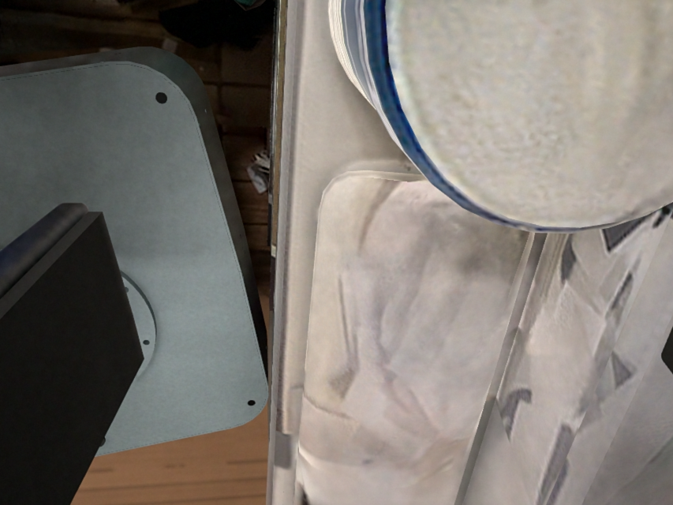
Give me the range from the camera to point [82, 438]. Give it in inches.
2.6 inches
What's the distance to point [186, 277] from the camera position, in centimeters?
67.2 centimeters
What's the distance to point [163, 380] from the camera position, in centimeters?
74.6 centimeters
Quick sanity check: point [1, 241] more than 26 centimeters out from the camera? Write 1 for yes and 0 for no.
1
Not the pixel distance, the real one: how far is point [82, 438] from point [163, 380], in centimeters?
73.2 centimeters
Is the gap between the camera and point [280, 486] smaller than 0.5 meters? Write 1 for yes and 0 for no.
1
